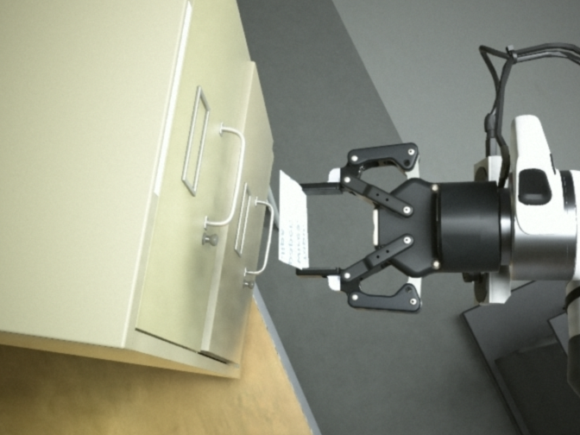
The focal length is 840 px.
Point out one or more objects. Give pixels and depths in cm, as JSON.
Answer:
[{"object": "paper label", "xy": [298, 238], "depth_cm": 69.6}]

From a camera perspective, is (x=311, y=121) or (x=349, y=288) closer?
(x=349, y=288)

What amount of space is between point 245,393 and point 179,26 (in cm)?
81.1

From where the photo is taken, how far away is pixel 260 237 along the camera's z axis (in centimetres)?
135.9

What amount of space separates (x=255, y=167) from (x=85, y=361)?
0.48 metres

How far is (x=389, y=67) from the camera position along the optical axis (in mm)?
2399

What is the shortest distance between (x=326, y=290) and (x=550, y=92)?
83.7cm

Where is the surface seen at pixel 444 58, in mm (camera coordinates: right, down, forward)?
(439, -454, 2396)

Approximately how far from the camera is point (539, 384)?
1.76 meters

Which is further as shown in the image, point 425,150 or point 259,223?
point 425,150

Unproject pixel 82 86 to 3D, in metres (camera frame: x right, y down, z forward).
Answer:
(-0.156, -0.098, 0.625)

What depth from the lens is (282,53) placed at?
2427 millimetres

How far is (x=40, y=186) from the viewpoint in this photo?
61.0 centimetres

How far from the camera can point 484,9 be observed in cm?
242.2

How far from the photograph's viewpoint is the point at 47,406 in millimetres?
1336

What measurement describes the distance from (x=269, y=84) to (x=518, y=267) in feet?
5.97

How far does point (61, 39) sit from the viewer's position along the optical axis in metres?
0.64

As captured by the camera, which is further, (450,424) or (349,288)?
(450,424)
